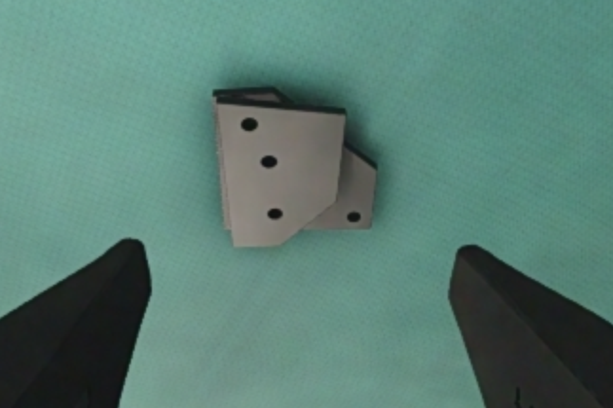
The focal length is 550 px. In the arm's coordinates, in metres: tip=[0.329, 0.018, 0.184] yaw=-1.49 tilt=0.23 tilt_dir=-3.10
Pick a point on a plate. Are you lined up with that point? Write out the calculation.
Plate: pixel (297, 169)
Going straight down, the gripper lands at: (291, 55)
Error right in the picture ≈ 0.002 m
Error up in the picture ≈ -0.036 m
Picture right, in the arm's axes = (cos(yaw), sin(yaw)) = (cos(-1.49), sin(-1.49)) = (0.081, -0.997)
Picture up, in the arm's axes = (-sin(yaw), cos(yaw)) = (0.997, 0.081)
Move = error right × picture right + error up × picture up = 0.002 × (0.081, -0.997) + (-0.036) × (0.997, 0.081) = (-0.036, -0.005) m
New position = tip + move = (0.329, 0.018) + (-0.036, -0.005) = (0.293, 0.013) m
Distance to move = √((-0.036)² + (-0.005)²) = 0.036 m
Lined up (within 0.02 m)? 0.036 ≥ 0.02, so no
